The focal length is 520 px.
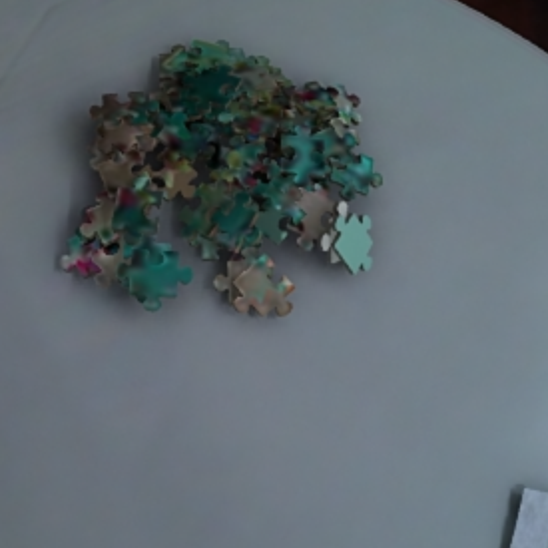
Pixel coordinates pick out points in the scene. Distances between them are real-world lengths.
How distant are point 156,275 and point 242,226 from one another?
2.8cm

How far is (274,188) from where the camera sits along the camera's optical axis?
154 mm

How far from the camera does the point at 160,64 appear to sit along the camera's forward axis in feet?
0.56

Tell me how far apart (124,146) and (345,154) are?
6.7 centimetres

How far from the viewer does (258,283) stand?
151 millimetres

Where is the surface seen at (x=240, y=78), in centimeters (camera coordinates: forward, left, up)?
(16.2, 0.8, 6.4)

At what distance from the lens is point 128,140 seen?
0.15 m

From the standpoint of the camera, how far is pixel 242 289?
0.490ft

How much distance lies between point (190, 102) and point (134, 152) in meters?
0.03

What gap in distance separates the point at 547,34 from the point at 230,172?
1.73 meters

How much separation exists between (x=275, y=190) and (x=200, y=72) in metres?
0.05

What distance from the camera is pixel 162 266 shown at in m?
0.14

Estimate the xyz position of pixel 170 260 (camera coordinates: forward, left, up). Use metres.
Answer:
(0.144, 0.029, 0.004)

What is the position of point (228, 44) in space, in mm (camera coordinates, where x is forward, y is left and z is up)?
(180, 12, 84)

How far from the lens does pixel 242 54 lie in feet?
0.59

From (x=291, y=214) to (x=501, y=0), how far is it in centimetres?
169.4

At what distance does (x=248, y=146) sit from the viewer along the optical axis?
0.16 meters

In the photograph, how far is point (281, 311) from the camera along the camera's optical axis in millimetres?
151
